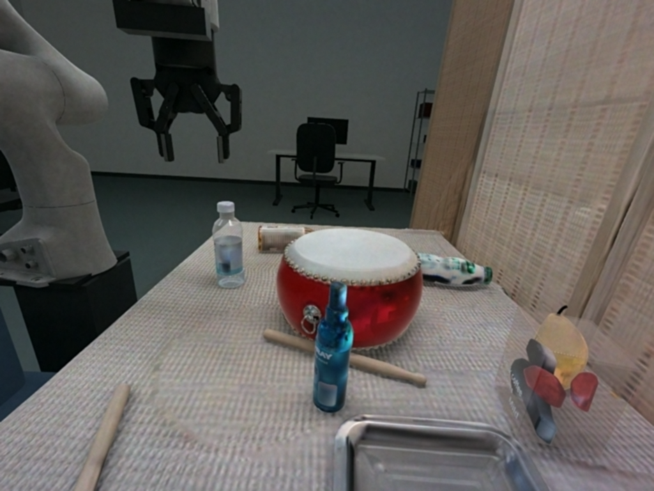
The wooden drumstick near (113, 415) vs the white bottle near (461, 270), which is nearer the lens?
The wooden drumstick.

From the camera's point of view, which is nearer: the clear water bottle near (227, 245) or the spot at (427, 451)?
The spot at (427, 451) is the nearer one.

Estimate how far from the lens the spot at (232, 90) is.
About 16.2 inches from the camera.

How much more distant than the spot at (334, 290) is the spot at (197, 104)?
Something like 4.1 inches.

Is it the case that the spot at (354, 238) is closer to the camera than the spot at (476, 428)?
no

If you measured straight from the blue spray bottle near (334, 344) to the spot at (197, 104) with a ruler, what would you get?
About 14.1 inches apart.

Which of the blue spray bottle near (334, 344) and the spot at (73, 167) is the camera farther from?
The spot at (73, 167).

